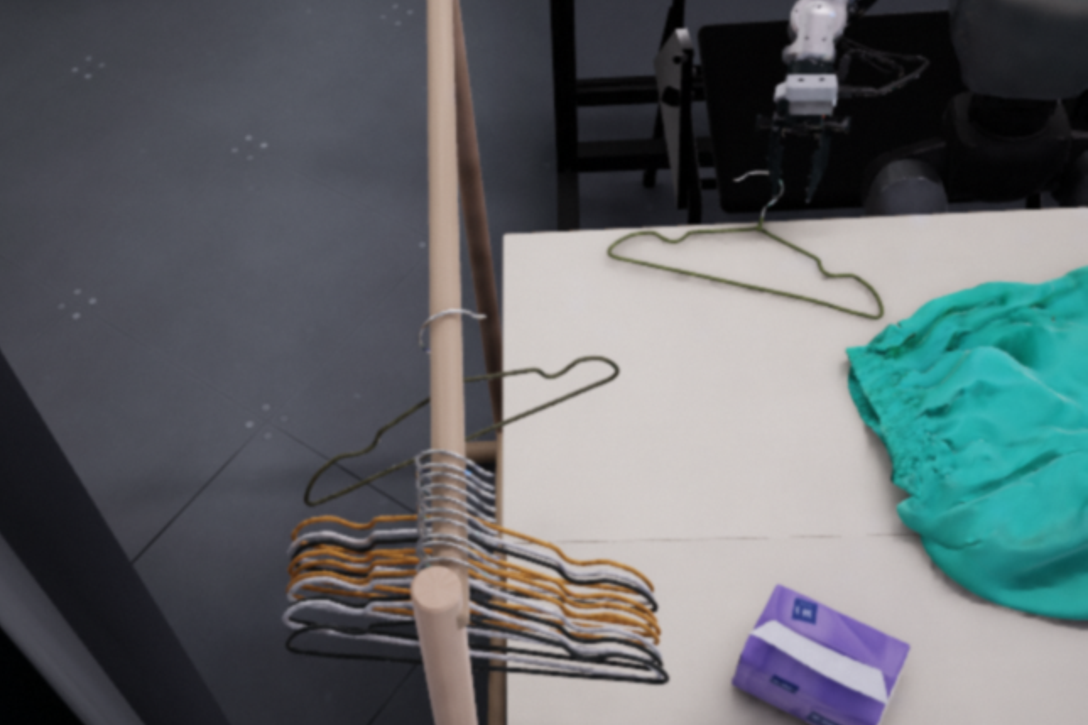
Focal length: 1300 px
How far is the wooden clothes rack at (x=448, y=120) from me, looking through this camera? Reply in plain English.
Answer: Looks like 1.119 m.
How far is the small purple tissue pack from me, looking through this camera? Reply in plain English.
Answer: Looks like 1.053 m.
narrower than 0.2 m, the small purple tissue pack? Answer yes or no.
Answer: yes
For the log: distance between the small purple tissue pack at (x=823, y=653) and the wooden clothes rack at (x=448, y=120)? Reply in plain English.
Answer: 0.543 m
